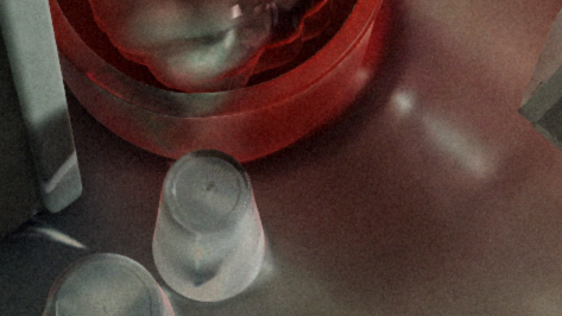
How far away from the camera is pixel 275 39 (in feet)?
2.958

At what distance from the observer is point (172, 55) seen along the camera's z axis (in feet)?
2.927

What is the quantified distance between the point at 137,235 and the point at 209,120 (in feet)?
0.251

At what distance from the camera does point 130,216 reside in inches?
37.00

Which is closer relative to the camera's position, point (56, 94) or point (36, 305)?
point (56, 94)

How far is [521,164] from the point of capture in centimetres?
95.3

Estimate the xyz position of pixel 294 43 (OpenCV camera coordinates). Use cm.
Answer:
(0.5, -4.8, 90.4)

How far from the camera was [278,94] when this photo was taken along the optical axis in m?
0.881

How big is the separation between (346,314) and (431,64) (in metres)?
0.121

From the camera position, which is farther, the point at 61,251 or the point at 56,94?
the point at 61,251

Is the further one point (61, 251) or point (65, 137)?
point (61, 251)

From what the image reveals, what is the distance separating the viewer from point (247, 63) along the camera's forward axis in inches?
35.33

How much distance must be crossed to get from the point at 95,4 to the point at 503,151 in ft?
0.634

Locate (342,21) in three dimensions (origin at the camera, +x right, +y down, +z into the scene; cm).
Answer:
(2.8, -6.1, 96.5)

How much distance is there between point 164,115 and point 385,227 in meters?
0.119

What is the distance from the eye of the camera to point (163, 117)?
887mm

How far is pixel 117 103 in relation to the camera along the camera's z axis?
2.939 feet
